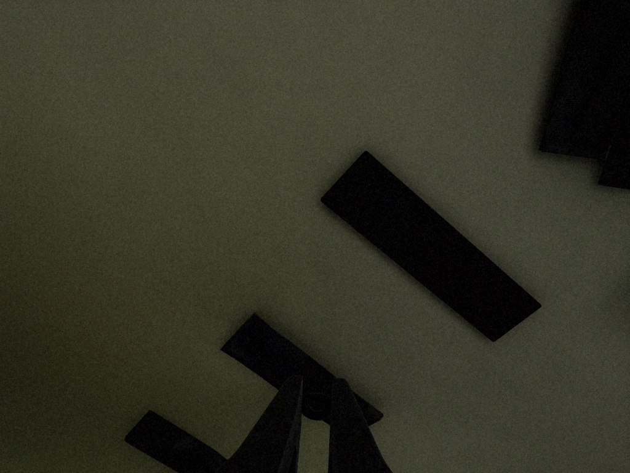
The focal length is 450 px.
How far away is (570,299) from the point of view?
110 mm

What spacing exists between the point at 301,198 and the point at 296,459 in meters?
0.057

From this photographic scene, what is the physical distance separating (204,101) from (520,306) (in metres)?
0.086

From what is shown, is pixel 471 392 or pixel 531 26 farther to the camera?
pixel 471 392

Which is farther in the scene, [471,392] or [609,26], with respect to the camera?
[471,392]

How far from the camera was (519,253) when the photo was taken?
106 mm

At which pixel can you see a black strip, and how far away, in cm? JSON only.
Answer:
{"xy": [365, 191], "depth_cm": 9.9}

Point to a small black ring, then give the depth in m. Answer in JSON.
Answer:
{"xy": [319, 414], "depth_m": 0.110}

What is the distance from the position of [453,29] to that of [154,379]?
115 mm

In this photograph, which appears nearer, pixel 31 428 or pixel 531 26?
pixel 531 26

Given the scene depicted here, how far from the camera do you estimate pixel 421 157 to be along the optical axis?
3.82 inches

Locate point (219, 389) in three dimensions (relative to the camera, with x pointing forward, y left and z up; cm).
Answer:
(12.9, 2.7, -4.3)

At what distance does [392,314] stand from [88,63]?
8.8 centimetres

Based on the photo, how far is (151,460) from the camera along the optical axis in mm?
144

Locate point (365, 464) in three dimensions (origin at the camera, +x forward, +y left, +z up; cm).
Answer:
(7.1, -0.8, -3.6)

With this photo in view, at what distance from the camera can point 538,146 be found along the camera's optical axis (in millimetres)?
95

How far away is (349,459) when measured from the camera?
0.073 metres

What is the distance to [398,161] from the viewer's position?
0.320ft

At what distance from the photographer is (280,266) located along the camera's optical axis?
11.0cm
